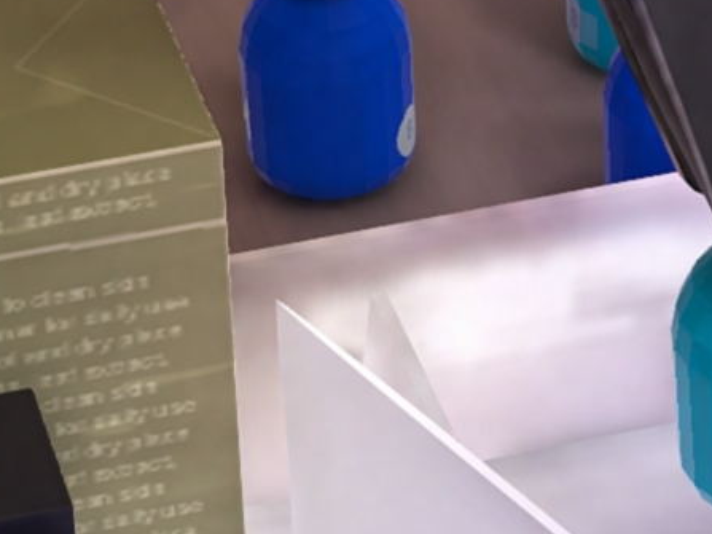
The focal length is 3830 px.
which one closer to camera, the point at (534, 238) or the point at (168, 134)?
The point at (168, 134)
Distance of the point at (370, 45) from camera < 790mm? Write 1 for yes and 0 for no.
1
For this photo, is the blue bottle near (332, 72) or the point at (161, 139) closer to the camera?
The point at (161, 139)
Guess how far the point at (255, 149) is from the lens.
593mm
